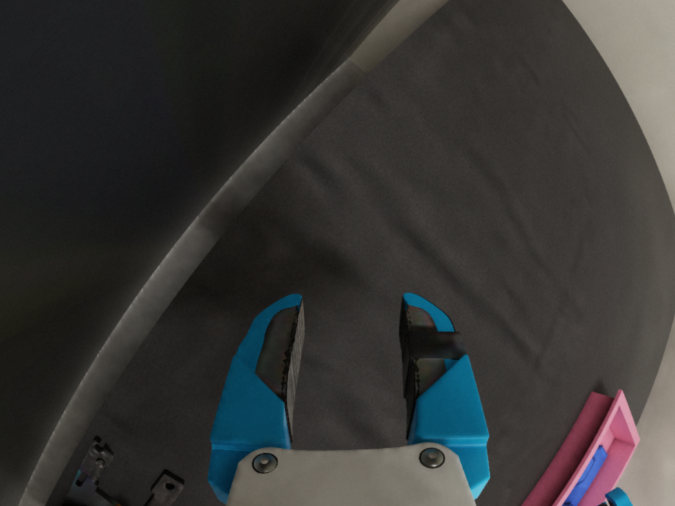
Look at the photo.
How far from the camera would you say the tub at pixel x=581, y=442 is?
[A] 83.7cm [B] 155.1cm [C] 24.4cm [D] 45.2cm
[D]
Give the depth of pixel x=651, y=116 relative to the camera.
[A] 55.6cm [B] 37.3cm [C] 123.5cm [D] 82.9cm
[A]
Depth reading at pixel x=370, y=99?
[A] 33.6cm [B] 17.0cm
[A]
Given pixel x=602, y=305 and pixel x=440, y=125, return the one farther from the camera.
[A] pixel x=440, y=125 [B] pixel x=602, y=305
[B]
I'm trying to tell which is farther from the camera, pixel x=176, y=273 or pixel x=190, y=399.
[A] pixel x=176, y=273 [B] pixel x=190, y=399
[A]
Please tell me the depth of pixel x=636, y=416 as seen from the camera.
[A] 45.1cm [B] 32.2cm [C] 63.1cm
[C]
